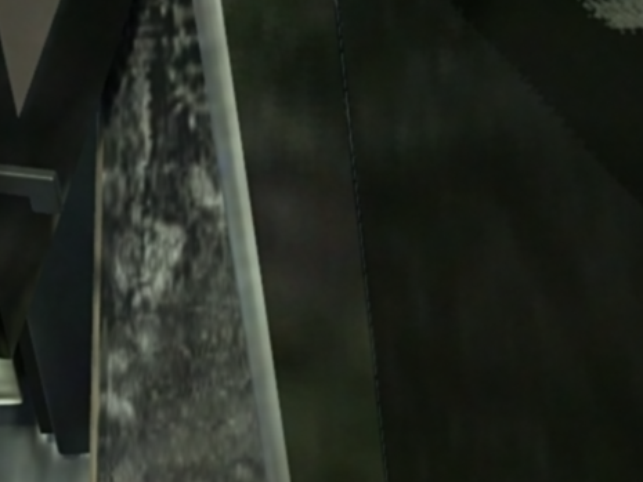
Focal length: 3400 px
<question>What depth does the camera see the point at <380, 386> at?
A: 873 mm
B: 493 mm
C: 1546 mm
D: 279 mm</question>
<answer>A</answer>
<question>I'd like the distance from the camera to the point at <143, 25>.
A: 736 mm
B: 1159 mm</question>
<answer>B</answer>
<question>From where this photo was taken, how far away is the point at <422, 432>?
A: 890 mm
B: 1526 mm</question>
<answer>A</answer>
<question>How far does the point at <132, 467> lie from the point of view of this shot?
A: 481 mm
B: 4917 mm
C: 2265 mm
D: 1043 mm</question>
<answer>D</answer>
<question>What is the distance between the camera and the point at <333, 254>?
A: 498 mm
B: 1387 mm
C: 2314 mm
D: 831 mm</question>
<answer>D</answer>
<question>In this picture, how far from the camera is the point at <327, 341>?
A: 858 mm
B: 1627 mm</question>
<answer>A</answer>
